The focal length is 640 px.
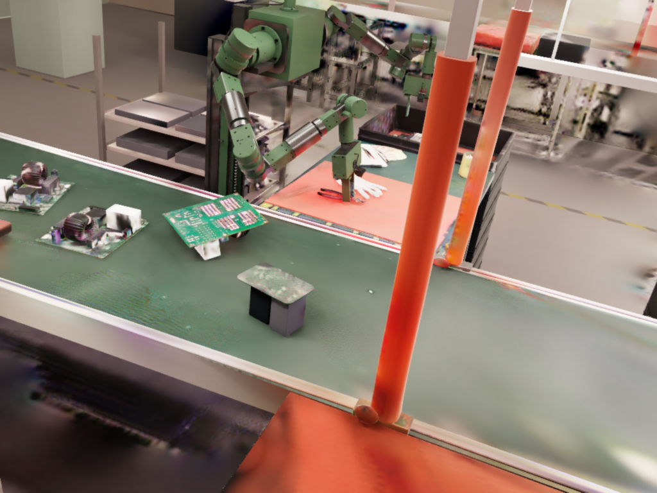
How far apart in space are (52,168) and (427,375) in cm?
131.6

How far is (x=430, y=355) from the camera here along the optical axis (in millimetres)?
1350

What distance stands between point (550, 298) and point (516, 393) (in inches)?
16.45

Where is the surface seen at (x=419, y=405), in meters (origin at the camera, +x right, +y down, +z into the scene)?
(0.171, 0.299, 1.212)

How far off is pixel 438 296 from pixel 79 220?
882 millimetres

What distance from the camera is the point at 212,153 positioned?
2.491 m

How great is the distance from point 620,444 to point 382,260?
716mm

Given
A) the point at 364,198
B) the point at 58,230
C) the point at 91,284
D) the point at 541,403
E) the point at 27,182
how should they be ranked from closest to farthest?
the point at 541,403 < the point at 91,284 < the point at 58,230 < the point at 27,182 < the point at 364,198

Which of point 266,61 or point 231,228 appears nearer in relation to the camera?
point 231,228

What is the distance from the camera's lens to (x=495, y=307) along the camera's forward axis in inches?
60.98

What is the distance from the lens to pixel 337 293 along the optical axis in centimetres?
152.2

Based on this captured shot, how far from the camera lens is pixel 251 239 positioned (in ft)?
5.590

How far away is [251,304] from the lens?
1383mm

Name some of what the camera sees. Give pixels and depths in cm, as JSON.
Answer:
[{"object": "white glove", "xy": [367, 185], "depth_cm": 208.1}, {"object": "green circuit board", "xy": [231, 210], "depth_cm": 168.0}, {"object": "red wrapped post", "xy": [514, 46], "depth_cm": 140.1}]

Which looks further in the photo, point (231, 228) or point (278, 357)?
point (231, 228)

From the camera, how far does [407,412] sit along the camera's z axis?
1.192 m

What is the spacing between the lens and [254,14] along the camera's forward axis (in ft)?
6.866

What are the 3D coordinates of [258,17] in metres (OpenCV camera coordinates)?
(-0.228, -0.743, 2.092)
